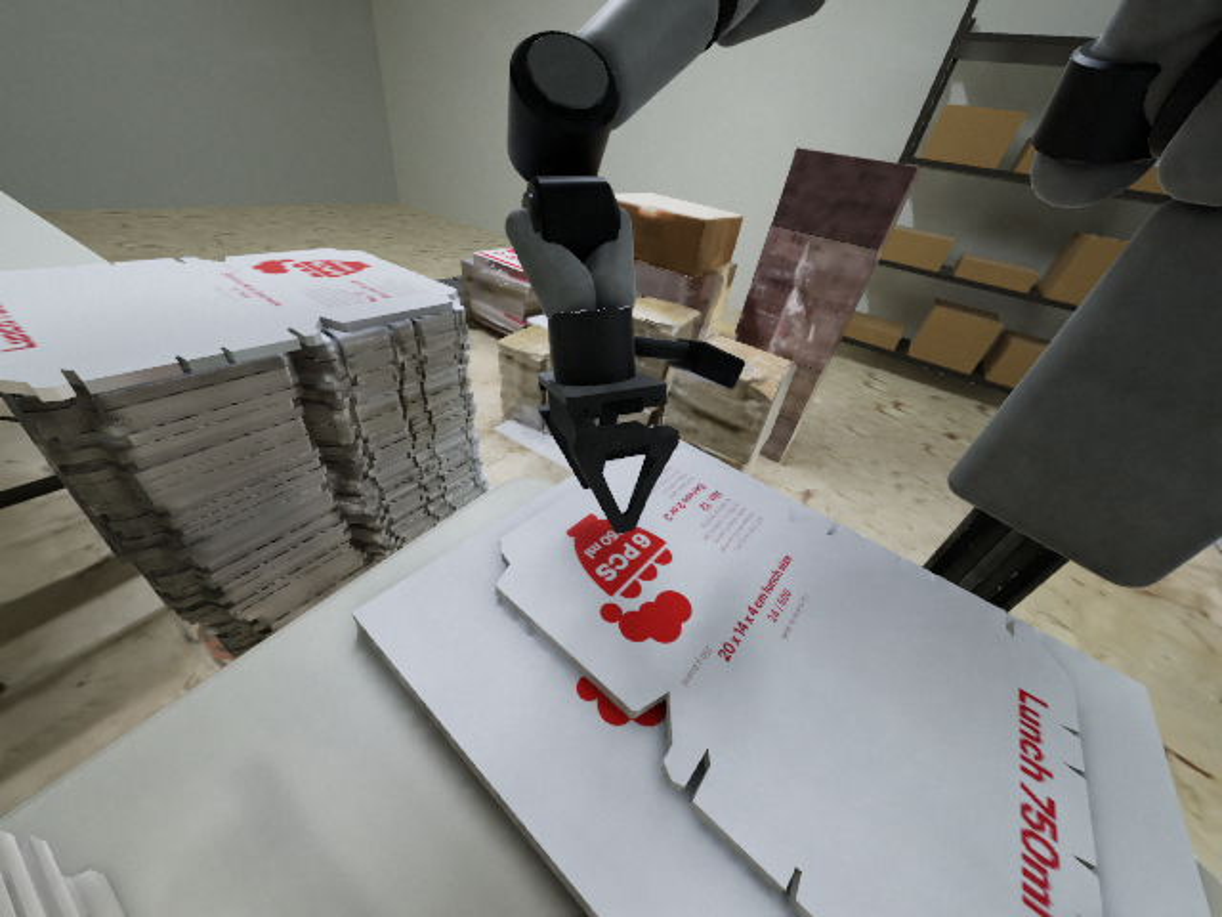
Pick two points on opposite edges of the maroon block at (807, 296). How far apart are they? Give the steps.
Actual span ~ 36.4 cm
Edges: (755, 271), (851, 317)
Span in the image = sqrt((851 - 755)**2 + (317 - 271)**2) = 106 px
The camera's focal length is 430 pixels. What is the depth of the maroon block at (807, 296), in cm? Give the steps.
Depth = focal length * actual span / span in the image = 430 * 36.4 / 106 = 147.7 cm
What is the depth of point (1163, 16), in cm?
28.8
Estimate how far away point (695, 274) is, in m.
1.488
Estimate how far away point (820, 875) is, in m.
0.207
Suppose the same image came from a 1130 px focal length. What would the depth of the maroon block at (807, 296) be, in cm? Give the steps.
Depth = focal length * actual span / span in the image = 1130 * 36.4 / 106 = 388.0 cm
